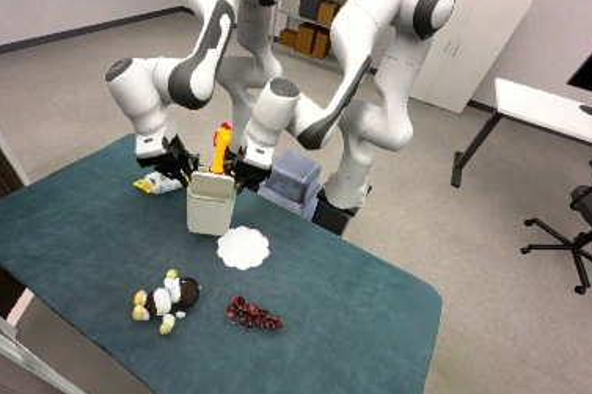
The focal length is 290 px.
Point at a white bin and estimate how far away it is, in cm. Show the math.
Pixel: (215, 201)
Edge pixels: (186, 197), (233, 206)
Apparent span = √((233 - 186)² + (206 - 197)²) = 48 px
Real span ≈ 13.2 cm
Depth = focal length × real span / apparent span = 290 × 13.2 / 48 = 79.8 cm
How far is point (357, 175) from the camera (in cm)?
104.1
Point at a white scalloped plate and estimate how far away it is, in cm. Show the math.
Pixel: (237, 240)
Edge pixels: (220, 248), (266, 248)
Apparent span = 266 - 220 = 46 px
Real span ≈ 15.3 cm
Depth = focal length × real span / apparent span = 290 × 15.3 / 46 = 96.5 cm
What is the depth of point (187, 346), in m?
0.75
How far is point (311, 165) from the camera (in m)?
1.33
